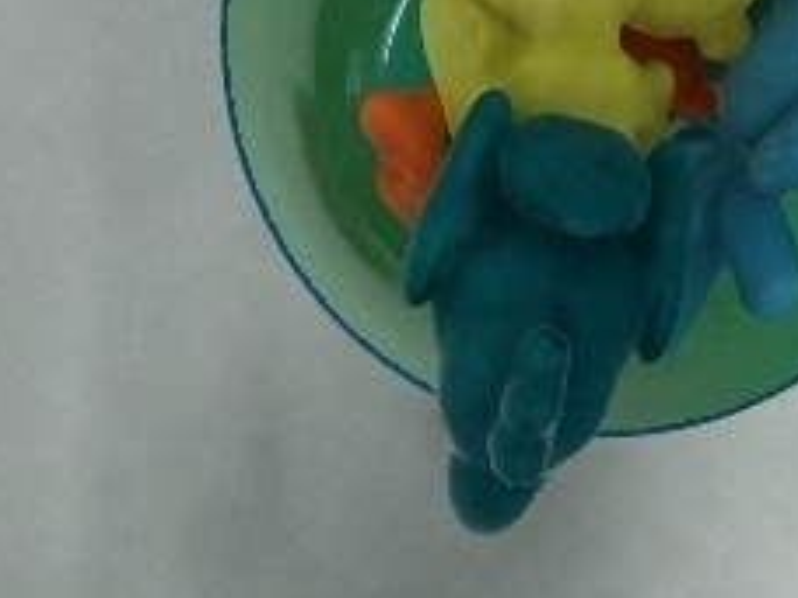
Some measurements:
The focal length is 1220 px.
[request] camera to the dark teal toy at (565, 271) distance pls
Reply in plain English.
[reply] I'd estimate 21.6 centimetres.
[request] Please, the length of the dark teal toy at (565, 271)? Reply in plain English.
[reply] About 7.9 centimetres.
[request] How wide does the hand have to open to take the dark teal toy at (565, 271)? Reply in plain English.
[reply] That'd be about 5.0 centimetres.
